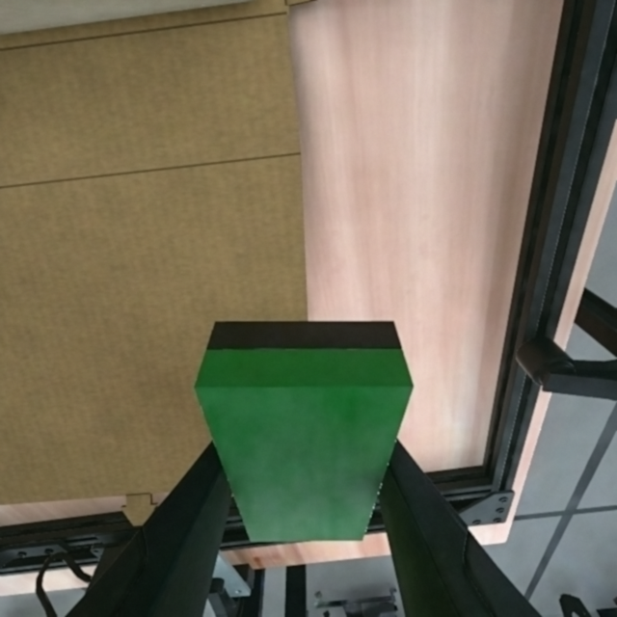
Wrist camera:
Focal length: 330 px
**For this image, is the spot at pixel (491, 442) less than 50 cm away from the camera? Return a boolean.**
True

**How far into the scene is the green box at (278, 388), counting from the camera in centimetres? No need to be exact.**
6

**Guess how far the spot at pixel (52, 344) is from the lens. (in centimetres) No need to be exact.**
16

**Who's farther from the camera here, the spot at pixel (149, 155) or the spot at pixel (316, 361)?**
spot at pixel (149, 155)

**Out of the spot at pixel (406, 60) and the spot at pixel (447, 339), which one is the farther away?**
spot at pixel (447, 339)

**Find the distance between the spot at pixel (240, 288) and the camera. (in centimetres) No need to be exact.**
16

